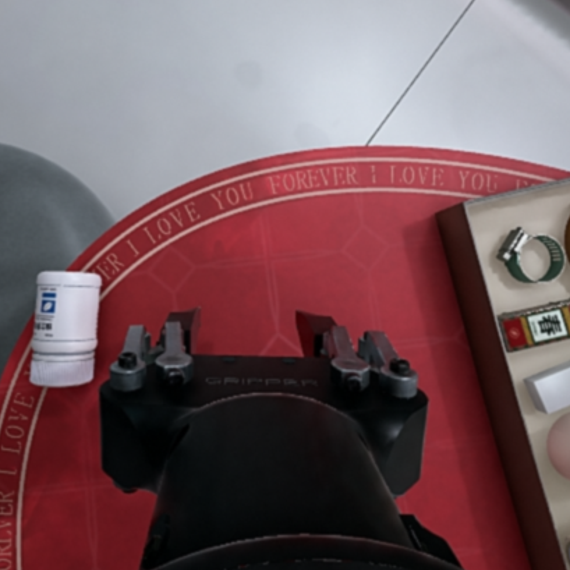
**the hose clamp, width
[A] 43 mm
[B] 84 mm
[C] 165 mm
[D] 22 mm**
[A] 43 mm

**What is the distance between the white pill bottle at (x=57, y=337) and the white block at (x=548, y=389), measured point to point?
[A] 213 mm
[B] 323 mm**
[B] 323 mm

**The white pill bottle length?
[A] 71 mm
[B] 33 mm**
[A] 71 mm

